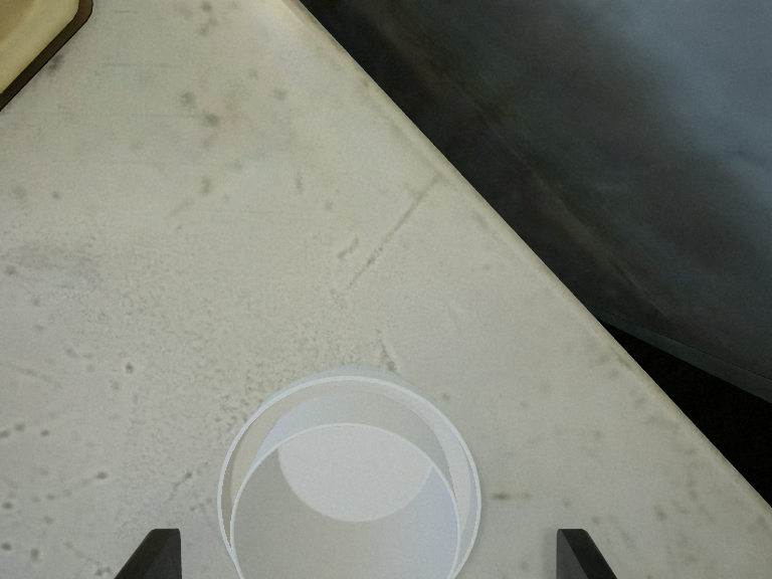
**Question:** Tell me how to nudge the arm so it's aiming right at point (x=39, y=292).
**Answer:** left 11.4 cm; up 5.5 cm

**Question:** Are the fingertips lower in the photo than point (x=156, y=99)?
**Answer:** yes

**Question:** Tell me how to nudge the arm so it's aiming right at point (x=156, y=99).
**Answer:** left 7.2 cm; up 11.9 cm

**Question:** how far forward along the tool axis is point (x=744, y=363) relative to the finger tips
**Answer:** approx. 30.4 cm

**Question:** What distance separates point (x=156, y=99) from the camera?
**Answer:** approx. 21.1 cm

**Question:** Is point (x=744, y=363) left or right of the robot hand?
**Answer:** right

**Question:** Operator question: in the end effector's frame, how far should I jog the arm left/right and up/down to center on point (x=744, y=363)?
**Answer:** right 26.4 cm; down 2.5 cm

